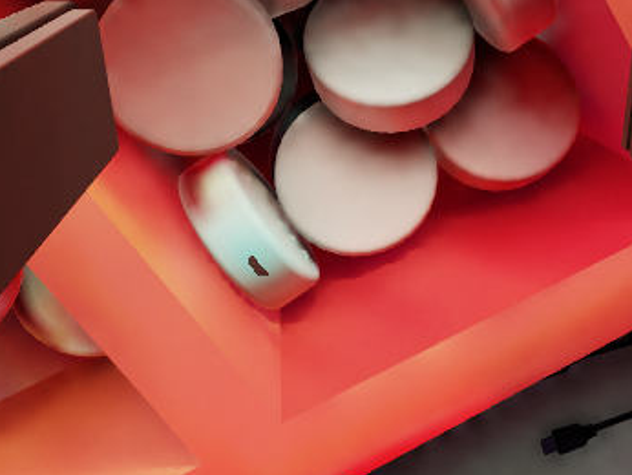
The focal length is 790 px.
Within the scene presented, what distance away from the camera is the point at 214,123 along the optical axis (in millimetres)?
219

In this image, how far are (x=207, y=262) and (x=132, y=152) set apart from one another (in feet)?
0.116

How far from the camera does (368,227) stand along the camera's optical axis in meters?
0.236

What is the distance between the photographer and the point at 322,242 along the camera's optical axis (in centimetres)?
23.6

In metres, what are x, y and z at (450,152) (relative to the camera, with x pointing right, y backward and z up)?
(0.040, -0.232, 0.025)

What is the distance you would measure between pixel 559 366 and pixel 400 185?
0.235 ft

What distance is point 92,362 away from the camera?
273 millimetres

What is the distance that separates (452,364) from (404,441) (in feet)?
0.074

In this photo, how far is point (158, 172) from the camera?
0.225m

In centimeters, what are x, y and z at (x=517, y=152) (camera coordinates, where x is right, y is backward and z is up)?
(6.1, -23.1, 2.6)

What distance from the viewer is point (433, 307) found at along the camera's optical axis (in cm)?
20.8

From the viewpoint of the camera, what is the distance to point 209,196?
0.714ft

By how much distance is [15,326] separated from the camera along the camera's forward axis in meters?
0.275

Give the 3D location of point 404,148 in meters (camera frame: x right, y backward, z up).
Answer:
(0.027, -0.235, 0.027)

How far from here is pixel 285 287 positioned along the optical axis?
0.225m
